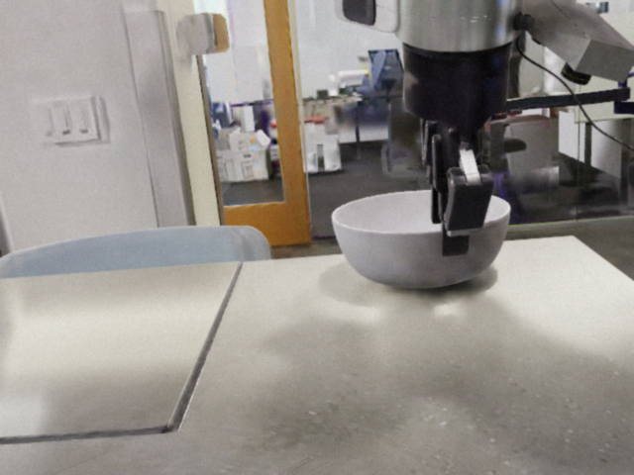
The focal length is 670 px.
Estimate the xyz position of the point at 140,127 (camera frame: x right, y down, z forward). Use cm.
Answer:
(-47.2, -29.5, 178.2)

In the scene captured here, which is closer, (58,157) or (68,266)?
(68,266)

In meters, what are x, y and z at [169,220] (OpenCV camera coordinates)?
(-0.406, -0.048, 1.843)

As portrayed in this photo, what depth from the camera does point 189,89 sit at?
201.4cm

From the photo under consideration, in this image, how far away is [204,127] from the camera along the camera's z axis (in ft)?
7.160

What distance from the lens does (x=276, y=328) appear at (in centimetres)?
57.0

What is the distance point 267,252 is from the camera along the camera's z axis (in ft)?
3.899

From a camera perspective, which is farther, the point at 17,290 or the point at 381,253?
the point at 17,290

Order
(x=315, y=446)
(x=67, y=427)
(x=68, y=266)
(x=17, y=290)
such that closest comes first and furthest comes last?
(x=315, y=446)
(x=67, y=427)
(x=17, y=290)
(x=68, y=266)

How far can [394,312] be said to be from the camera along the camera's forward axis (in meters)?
0.582

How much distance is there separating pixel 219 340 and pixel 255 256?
64.4 centimetres

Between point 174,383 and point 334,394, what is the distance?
121 millimetres

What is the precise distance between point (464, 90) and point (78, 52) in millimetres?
1529

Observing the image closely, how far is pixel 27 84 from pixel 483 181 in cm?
162.2

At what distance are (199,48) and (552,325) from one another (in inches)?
65.29

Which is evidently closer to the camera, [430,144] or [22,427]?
[22,427]

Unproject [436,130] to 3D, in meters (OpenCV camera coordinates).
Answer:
(0.091, -0.082, 0.510)

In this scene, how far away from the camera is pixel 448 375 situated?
1.520 feet

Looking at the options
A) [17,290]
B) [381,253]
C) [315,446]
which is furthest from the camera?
[17,290]

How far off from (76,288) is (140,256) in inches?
19.04

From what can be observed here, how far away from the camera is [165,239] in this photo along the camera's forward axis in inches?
47.70

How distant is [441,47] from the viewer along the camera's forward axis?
421 mm

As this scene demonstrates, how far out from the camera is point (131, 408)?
18.00 inches
